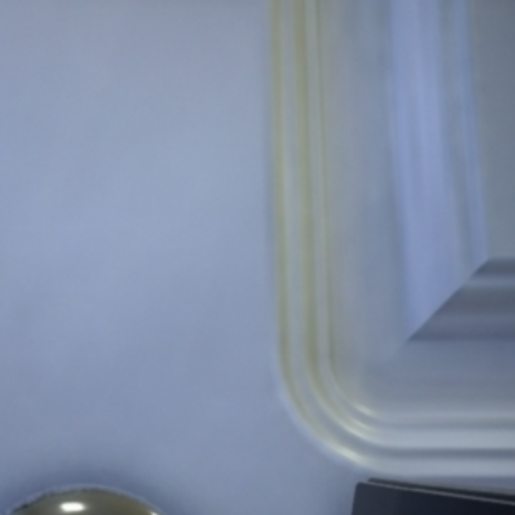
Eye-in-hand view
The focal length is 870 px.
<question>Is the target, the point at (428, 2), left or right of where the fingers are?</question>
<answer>right</answer>
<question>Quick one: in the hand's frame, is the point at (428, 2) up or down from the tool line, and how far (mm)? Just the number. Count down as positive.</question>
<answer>-41</answer>
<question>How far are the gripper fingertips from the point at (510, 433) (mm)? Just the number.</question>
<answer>60</answer>
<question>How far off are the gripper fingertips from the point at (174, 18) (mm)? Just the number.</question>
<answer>77</answer>
